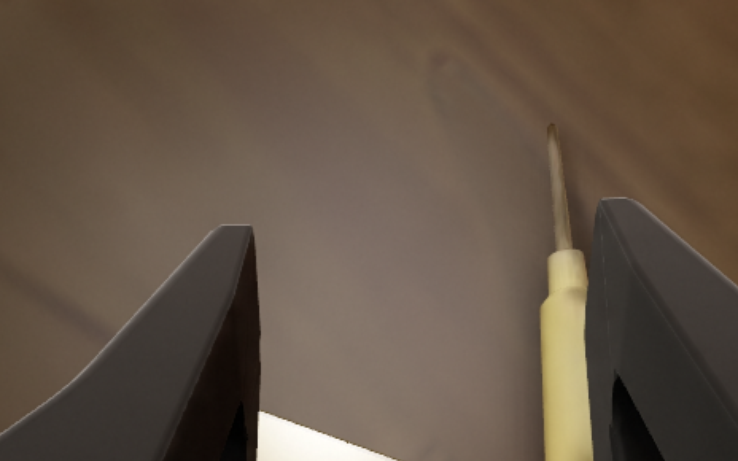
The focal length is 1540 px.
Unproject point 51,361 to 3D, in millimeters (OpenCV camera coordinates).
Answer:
(-37, 15, 182)

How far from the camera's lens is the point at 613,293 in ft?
0.368

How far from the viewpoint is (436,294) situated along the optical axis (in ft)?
0.600

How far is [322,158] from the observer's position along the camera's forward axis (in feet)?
0.618

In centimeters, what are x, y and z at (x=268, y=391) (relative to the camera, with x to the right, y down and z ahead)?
(-1.2, 1.9, 18.0)

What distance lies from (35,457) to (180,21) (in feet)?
0.391

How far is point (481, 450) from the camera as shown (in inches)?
6.99

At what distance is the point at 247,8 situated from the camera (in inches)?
7.66

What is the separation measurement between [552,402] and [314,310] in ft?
0.101

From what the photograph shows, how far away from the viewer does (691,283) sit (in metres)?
0.099

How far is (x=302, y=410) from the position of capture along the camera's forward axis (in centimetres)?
17.9

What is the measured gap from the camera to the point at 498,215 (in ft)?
0.609

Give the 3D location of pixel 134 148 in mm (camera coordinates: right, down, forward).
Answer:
(-29, -10, 189)

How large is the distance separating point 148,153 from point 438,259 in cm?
3.8

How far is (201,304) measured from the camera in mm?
104
